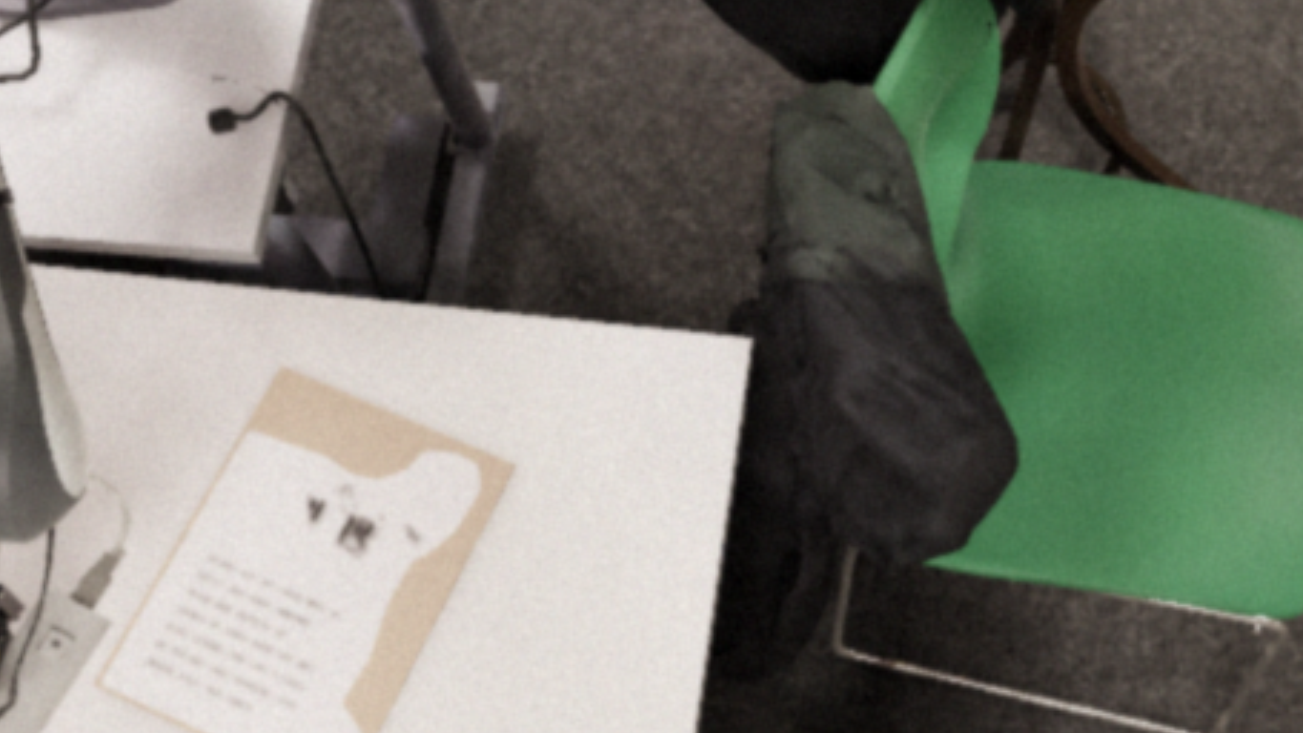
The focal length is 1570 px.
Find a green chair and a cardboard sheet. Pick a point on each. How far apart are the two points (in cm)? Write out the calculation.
Green chair: pixel (1204, 405), depth ≈ 155.5 cm
Cardboard sheet: pixel (365, 536), depth ≈ 122.8 cm
Difference across the image ≈ 76.3 cm
Depth difference = 155.5 - 122.8 = 32.7 cm
Straight-line distance = sqrt(difference across the image^2 + depth difference^2) = sqrt(76.3^2 + 32.7^2) = 83.0 cm
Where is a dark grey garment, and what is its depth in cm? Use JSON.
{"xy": [840, 153], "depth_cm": 127.4}
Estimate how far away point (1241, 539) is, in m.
1.490
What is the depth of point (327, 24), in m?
2.289
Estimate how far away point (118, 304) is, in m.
1.314
